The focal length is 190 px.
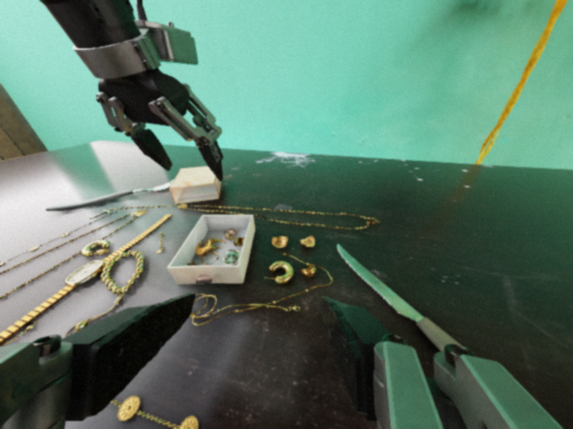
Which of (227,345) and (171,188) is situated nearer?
(227,345)

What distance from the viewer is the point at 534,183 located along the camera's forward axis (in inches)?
14.27

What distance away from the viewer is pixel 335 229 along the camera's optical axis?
0.251 metres

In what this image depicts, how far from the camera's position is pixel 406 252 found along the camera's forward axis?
215 mm

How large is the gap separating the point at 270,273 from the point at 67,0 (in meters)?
0.245

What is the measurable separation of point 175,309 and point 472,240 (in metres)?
0.315

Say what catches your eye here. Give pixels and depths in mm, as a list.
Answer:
- grey handled fork [50,208]: 281 mm
- gold disc necklace [124,411]: 109 mm
- gold eye pendant necklace [138,212]: 286 mm
- cream box sleeve [201,179]: 317 mm
- small white box tray [212,274]: 172 mm
- gold bead bracelet [104,275]: 184 mm

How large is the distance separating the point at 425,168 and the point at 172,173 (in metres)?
0.577

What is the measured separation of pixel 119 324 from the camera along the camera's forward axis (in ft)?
0.211

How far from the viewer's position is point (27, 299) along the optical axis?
17.0cm

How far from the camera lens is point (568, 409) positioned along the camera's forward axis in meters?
0.110

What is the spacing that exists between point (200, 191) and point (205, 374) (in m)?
0.283

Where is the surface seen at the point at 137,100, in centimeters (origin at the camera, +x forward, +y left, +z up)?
(18.1, 14.4, 11.0)

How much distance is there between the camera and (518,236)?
23.6cm

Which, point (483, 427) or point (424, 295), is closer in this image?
point (483, 427)

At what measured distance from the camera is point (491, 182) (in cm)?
36.7

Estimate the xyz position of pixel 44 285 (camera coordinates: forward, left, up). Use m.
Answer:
(0.182, 0.235, -0.069)

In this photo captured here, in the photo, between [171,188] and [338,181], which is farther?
[338,181]
